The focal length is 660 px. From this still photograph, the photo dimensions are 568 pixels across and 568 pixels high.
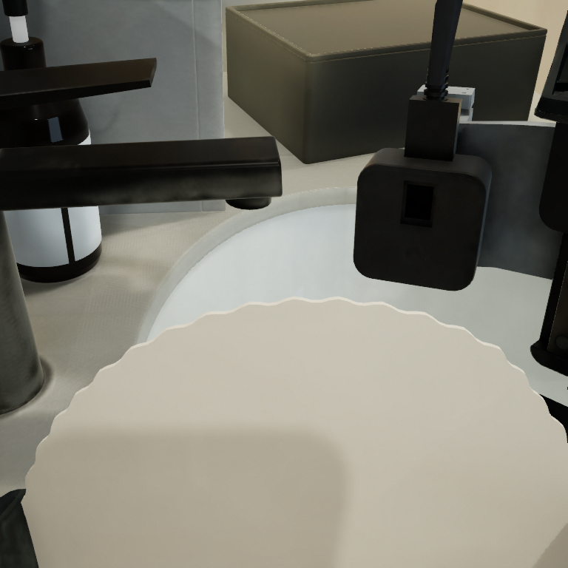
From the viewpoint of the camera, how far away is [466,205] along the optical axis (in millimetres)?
211

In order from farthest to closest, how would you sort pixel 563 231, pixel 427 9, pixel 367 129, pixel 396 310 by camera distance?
pixel 427 9
pixel 367 129
pixel 563 231
pixel 396 310

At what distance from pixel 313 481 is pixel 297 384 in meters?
0.015

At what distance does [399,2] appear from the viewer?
2.387ft

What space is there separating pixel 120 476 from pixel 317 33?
22.90 inches

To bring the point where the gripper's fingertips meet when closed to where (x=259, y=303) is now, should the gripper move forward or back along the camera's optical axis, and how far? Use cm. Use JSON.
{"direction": "back", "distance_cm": 1.7}

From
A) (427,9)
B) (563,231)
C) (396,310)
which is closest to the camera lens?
(396,310)

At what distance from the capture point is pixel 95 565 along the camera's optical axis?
0.093 metres

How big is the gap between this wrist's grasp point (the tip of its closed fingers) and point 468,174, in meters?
0.144

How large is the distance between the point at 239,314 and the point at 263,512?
3.0cm

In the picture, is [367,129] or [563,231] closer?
[563,231]

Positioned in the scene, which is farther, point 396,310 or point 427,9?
point 427,9

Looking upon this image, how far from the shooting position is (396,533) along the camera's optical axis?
0.091 metres

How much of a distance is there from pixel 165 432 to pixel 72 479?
0.049 feet

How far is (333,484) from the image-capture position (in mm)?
87

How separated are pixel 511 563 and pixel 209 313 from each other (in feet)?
0.184

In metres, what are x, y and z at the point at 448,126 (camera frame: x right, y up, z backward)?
(0.053, 0.051, -0.214)

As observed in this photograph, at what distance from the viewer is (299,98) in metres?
0.556

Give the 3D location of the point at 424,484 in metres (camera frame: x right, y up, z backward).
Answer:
(0.018, -0.026, -0.087)

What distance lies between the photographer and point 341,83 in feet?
1.803

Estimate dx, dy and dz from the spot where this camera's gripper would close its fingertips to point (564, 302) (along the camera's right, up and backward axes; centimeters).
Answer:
(8.7, 2.8, -11.7)

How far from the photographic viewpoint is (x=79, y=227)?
1.332ft

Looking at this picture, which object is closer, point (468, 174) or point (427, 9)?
point (468, 174)

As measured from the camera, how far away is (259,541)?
0.091m

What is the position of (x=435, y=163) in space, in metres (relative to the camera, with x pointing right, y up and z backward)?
(0.049, 0.039, -0.216)

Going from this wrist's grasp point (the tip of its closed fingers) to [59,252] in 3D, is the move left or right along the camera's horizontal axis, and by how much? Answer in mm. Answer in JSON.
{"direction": "left", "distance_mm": 140}

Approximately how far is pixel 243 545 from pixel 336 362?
31mm
